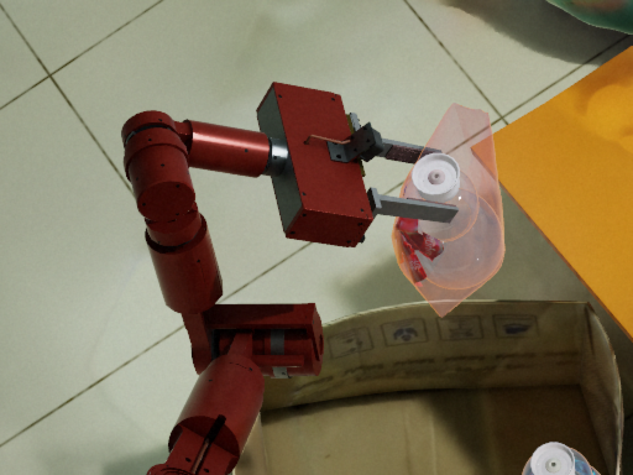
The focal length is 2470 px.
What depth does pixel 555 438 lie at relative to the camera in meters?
2.79

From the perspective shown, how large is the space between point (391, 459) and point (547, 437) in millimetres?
180

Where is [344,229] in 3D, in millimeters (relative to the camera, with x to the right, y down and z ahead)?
(26, -7, 2307)

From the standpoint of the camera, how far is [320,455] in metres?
2.84

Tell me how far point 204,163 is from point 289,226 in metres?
0.10

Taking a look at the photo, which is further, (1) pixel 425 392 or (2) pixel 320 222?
(1) pixel 425 392

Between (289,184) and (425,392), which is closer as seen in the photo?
(289,184)

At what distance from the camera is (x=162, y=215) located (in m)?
2.23

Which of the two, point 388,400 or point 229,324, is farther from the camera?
point 388,400

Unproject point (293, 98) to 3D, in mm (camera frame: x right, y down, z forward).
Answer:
(-22, -133, 2371)

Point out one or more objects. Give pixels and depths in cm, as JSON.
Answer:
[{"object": "bagged bottle", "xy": [472, 170], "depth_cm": 238.6}]

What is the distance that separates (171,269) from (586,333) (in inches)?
22.99

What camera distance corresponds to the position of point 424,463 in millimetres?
2812

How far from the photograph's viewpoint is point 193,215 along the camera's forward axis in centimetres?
230.1

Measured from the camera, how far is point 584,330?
106.80 inches

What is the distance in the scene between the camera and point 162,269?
232.9cm

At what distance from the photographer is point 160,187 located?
86.90 inches

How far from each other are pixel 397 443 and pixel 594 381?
244 millimetres
